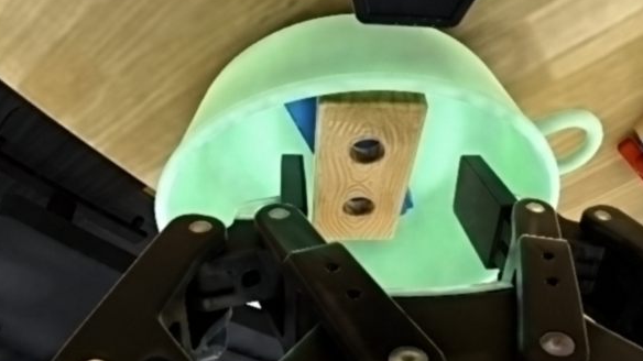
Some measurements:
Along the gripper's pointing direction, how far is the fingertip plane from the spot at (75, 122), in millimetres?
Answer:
About 60 millimetres, forward only.
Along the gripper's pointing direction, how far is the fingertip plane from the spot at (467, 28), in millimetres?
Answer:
About 33 millimetres, forward only.
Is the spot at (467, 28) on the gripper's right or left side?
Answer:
Right, no doubt.
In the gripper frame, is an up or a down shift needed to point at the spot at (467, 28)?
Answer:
Move the gripper up.
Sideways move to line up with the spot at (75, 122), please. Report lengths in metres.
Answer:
That's 0.131 metres left.
